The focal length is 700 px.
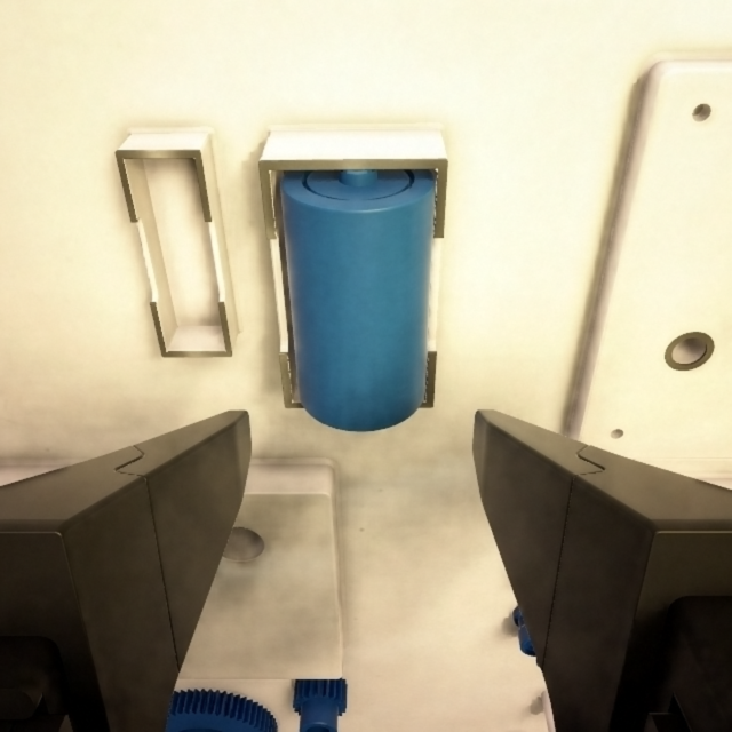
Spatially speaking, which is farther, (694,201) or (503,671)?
(503,671)

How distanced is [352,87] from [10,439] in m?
0.15

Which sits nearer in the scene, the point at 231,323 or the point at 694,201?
the point at 694,201

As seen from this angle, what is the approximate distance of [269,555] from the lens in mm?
226

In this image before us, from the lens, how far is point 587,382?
0.631ft

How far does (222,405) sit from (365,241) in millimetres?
88

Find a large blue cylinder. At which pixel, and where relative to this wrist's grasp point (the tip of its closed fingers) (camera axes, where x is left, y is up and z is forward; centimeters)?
[381,382], offset (-0.4, 0.9, 1.2)

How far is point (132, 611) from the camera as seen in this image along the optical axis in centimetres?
9.1

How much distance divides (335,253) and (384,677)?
22.0cm

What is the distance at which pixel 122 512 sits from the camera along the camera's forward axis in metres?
0.09

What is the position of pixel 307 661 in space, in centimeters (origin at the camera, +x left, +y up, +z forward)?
(2.2, -11.2, 26.4)

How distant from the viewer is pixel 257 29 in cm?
14.5

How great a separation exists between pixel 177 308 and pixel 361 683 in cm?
19.5

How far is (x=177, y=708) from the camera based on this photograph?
0.971 feet

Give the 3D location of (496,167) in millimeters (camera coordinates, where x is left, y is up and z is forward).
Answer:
(-31, 46, 163)

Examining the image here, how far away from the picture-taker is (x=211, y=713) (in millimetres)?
296

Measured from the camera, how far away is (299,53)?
5.83 inches

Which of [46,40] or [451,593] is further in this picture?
[451,593]
